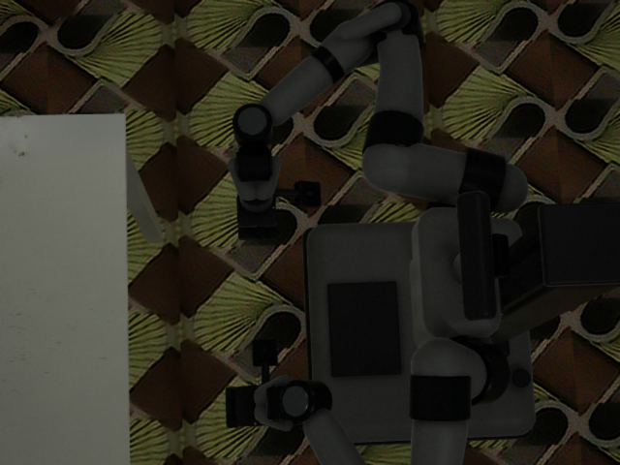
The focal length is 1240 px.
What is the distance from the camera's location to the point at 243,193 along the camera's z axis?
2034 millimetres

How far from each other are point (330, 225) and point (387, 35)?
775 millimetres

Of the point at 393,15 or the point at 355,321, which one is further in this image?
the point at 355,321

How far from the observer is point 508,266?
1713mm

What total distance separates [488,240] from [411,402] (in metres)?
0.254

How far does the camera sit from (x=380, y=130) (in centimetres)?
188.5

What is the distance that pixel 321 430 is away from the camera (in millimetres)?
1846

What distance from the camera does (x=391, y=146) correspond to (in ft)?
6.130

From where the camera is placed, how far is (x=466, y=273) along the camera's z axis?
170.1 cm

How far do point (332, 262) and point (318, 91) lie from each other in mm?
722

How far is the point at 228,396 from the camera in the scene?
6.752 feet

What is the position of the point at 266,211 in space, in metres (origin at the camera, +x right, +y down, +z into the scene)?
(-0.073, -0.035, 2.097)

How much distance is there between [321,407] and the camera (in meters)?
1.874

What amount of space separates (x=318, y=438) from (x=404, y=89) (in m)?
0.551

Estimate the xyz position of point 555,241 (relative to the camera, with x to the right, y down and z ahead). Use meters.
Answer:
(0.325, 0.012, 1.639)

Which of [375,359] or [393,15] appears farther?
[375,359]

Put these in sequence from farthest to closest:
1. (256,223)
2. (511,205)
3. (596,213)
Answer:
1. (256,223)
2. (511,205)
3. (596,213)

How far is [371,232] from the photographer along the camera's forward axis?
2.684m

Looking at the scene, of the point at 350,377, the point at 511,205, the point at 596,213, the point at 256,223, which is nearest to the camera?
the point at 596,213

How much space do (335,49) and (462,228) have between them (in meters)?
0.443

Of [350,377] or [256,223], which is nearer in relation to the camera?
[256,223]

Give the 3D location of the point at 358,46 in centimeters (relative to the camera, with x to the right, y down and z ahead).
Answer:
(7.9, -30.3, 201.0)

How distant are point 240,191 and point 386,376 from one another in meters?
0.754
